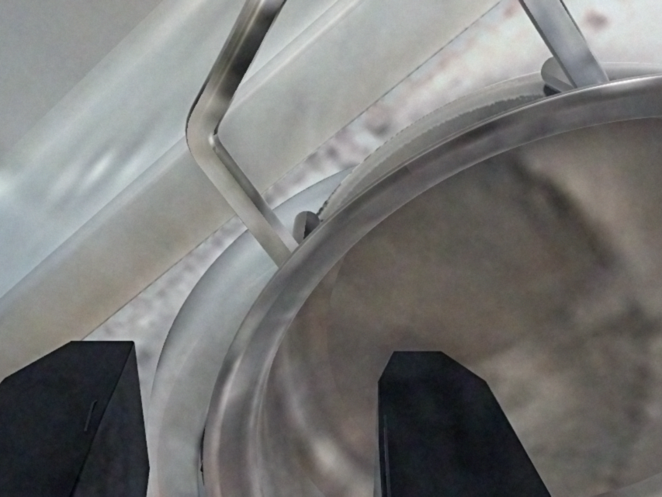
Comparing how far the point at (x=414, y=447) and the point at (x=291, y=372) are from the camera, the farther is the point at (x=291, y=372).
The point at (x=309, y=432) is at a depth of 12.2 cm.
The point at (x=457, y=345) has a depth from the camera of 11.7 cm.
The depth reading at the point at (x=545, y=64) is 8.3 cm.
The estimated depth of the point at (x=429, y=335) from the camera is 11.6 cm.
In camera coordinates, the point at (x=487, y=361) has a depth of 11.9 cm.
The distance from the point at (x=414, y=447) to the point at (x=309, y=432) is 4.7 cm.
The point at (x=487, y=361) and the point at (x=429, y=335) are 1.0 cm apart.
